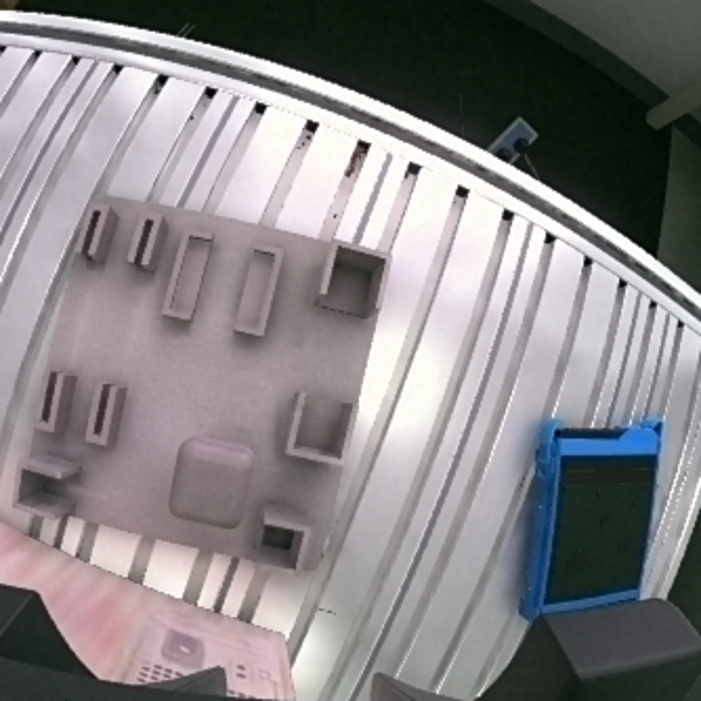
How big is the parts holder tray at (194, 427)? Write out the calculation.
Actual size ≈ 21.7 cm
Edges: (163, 541), (239, 220)
Size in pixels = √((239 - 163)² + (541 - 220)²) = 330 px
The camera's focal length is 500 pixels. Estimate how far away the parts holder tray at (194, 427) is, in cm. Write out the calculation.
Distance from the camera = focal length · actual size / size in pixels = 500 · 21.7 / 330 = 32.9 cm
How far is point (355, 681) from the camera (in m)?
0.34
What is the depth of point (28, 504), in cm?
26.7
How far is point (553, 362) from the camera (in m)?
0.34
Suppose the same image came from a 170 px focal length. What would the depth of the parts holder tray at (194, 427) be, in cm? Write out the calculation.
Distance from the camera = focal length · actual size / size in pixels = 170 · 21.7 / 330 = 11.2 cm
